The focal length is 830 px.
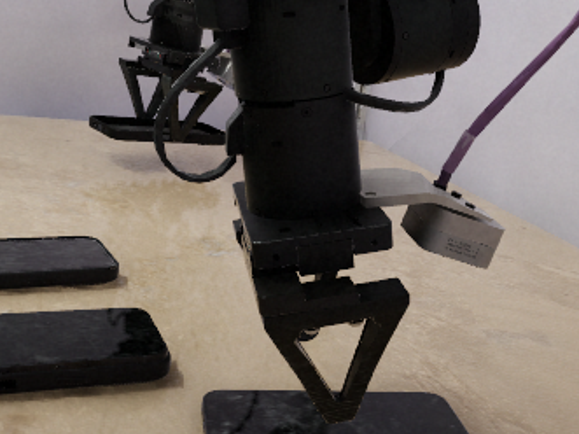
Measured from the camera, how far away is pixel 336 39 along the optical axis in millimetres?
376

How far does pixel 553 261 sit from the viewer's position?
0.851 metres

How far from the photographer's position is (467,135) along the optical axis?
0.446 metres

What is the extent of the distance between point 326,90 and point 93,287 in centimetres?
31.6

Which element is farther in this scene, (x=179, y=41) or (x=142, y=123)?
(x=142, y=123)

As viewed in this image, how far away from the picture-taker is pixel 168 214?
826 millimetres

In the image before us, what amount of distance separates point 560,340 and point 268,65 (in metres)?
0.390

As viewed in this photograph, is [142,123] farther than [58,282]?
Yes

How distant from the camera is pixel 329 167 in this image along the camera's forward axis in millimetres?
389

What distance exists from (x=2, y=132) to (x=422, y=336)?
2.146 ft

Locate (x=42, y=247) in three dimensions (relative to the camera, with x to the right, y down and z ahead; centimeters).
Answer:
(-18.5, 2.3, 65.7)

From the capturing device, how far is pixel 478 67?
110.6cm

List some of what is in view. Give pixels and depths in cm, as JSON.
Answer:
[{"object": "black phone", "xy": [284, 422], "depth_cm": 45.7}, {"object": "phone case", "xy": [13, 282], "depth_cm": 59.9}]

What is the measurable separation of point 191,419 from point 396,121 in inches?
35.69

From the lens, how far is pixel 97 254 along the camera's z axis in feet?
2.151

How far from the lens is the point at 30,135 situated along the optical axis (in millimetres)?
1059

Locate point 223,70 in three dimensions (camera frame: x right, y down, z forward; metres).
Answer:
(-0.077, -0.173, 0.996)
